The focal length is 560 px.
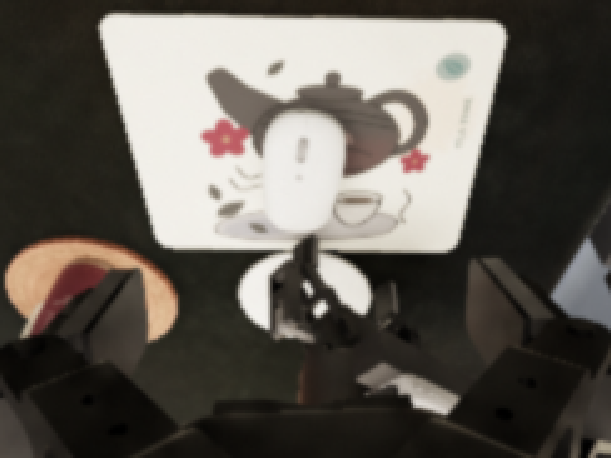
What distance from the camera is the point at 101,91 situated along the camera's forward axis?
1.303 ft

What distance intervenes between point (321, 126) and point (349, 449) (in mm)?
327

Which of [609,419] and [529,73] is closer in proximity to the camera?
[609,419]

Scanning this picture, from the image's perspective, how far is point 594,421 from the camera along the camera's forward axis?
0.101 metres

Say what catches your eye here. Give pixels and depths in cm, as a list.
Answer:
- white mouse [301,193]: 40.9 cm

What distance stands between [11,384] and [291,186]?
320 mm

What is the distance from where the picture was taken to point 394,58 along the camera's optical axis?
1.200ft

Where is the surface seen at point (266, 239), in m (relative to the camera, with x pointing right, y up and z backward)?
(-0.032, -0.008, -0.486)

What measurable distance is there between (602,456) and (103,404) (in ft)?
2.773

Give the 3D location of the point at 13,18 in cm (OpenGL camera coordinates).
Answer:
(-18.6, 13.5, -36.4)

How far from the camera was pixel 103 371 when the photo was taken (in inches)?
3.39

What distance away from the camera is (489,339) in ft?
0.433

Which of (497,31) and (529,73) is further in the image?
(529,73)

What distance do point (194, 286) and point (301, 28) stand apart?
0.279m

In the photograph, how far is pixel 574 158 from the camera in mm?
418

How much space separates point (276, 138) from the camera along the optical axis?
1.284 ft

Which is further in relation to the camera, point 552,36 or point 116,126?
point 116,126

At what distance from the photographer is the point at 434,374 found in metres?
0.352
